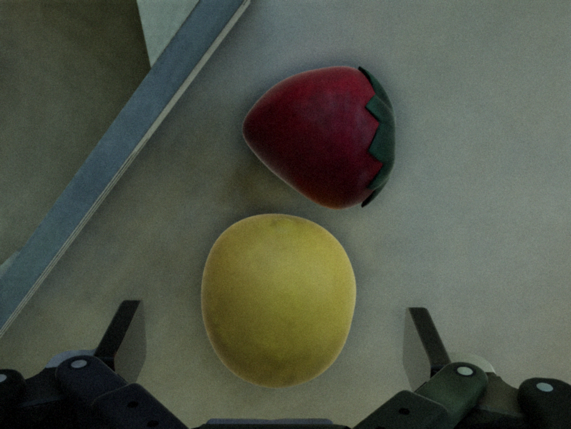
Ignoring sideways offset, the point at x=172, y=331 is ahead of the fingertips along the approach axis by 3cm.
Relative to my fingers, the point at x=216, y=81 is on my left.
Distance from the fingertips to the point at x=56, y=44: 12cm.
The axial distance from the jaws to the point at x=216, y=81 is 3cm.
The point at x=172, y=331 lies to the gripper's left.
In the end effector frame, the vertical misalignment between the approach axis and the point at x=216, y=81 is 8cm up.
